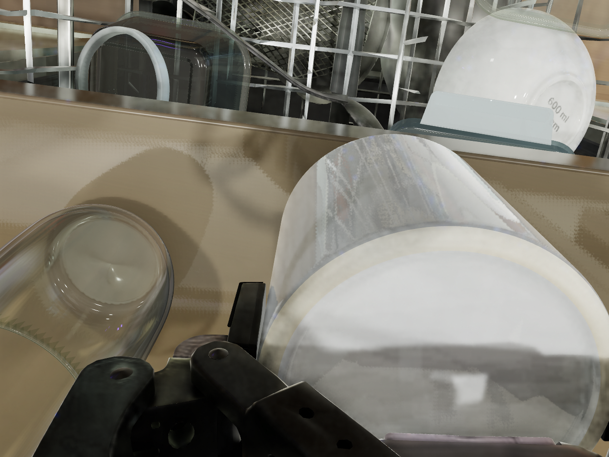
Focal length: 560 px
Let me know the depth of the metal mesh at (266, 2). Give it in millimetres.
677 mm.

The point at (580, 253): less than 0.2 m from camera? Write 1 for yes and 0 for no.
0

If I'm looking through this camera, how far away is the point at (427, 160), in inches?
6.5 in.

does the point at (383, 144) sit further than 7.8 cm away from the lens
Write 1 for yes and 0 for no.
1

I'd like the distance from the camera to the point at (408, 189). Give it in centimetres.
13.6 cm.

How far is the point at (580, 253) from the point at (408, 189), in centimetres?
17.6 cm.

